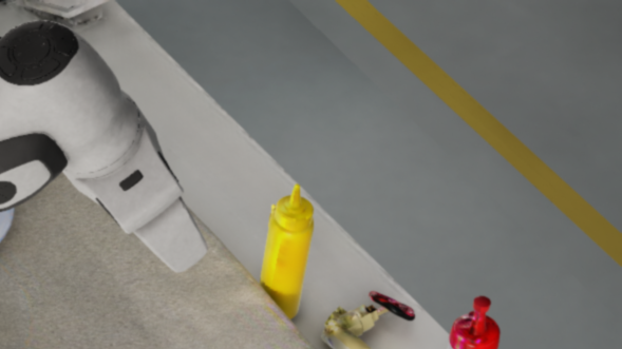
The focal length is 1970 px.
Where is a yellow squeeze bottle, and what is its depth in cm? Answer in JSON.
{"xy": [275, 271], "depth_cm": 204.6}
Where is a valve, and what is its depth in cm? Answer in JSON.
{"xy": [334, 334], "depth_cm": 205.9}
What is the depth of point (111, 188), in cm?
171.0
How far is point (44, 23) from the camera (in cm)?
163.9
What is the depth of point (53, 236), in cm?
208.3
